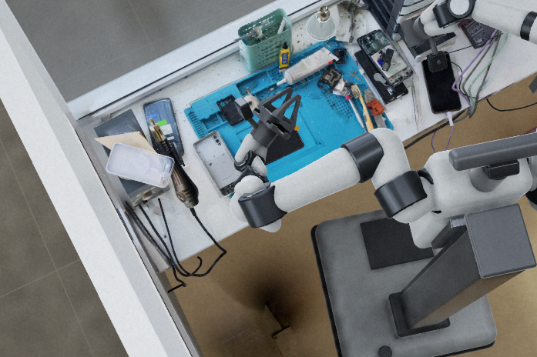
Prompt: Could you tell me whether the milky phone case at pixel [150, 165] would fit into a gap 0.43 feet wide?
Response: yes

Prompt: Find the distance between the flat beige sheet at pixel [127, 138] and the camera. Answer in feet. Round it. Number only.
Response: 7

